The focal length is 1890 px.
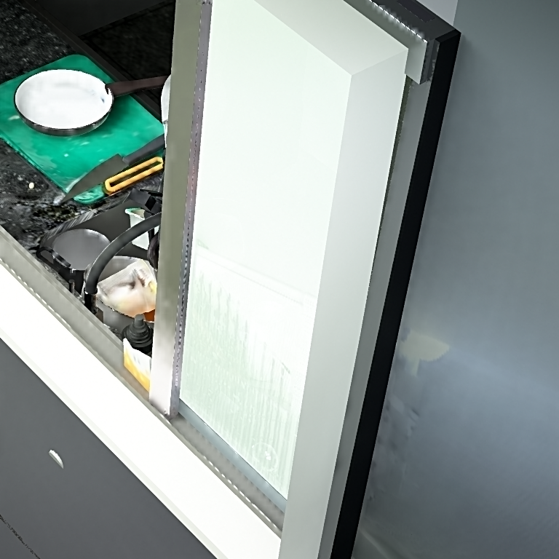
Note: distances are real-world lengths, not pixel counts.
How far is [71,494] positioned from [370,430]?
1059 millimetres

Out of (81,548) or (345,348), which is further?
(81,548)

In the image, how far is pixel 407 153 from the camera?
7.285 ft

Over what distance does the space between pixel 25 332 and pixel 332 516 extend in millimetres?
679

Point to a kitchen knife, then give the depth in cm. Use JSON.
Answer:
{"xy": [84, 183], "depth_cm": 360.9}

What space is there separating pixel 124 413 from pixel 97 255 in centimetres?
65.1

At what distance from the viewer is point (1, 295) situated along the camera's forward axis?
123.59 inches

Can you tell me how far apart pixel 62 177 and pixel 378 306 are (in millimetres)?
1365

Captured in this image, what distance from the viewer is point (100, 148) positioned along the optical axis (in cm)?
369.3

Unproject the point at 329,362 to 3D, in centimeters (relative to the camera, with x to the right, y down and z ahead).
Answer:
(6.4, 10.7, 243.4)

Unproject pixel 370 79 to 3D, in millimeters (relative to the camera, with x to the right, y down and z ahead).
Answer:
(101, -223, 2109)

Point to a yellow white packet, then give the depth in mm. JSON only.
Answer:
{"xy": [143, 372], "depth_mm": 2990}

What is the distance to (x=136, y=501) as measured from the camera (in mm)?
3276

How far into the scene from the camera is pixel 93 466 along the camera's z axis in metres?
3.355

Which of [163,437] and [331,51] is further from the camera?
[163,437]

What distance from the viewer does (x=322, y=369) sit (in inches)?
95.72

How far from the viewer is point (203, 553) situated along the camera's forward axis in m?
3.156

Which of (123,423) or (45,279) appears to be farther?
(45,279)

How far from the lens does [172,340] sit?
9.336ft
